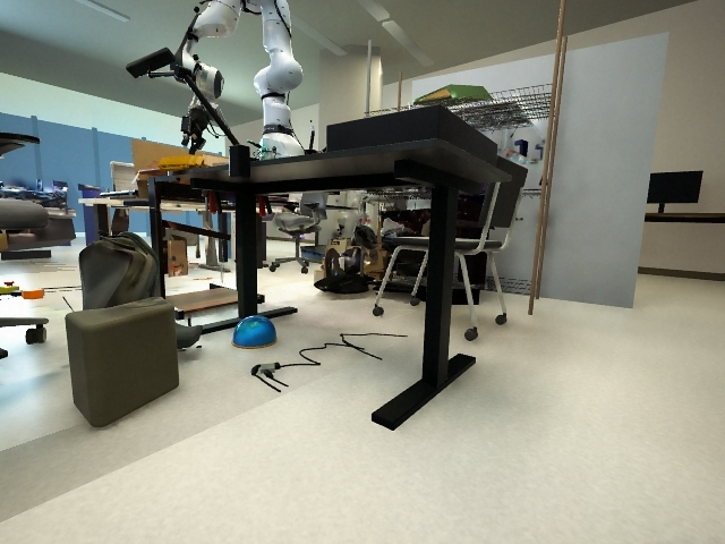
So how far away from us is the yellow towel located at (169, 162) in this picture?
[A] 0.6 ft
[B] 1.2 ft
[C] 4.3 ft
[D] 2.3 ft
[C]
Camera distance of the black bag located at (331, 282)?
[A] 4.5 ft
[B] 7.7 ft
[B]
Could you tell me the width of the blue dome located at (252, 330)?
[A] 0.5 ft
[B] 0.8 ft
[A]
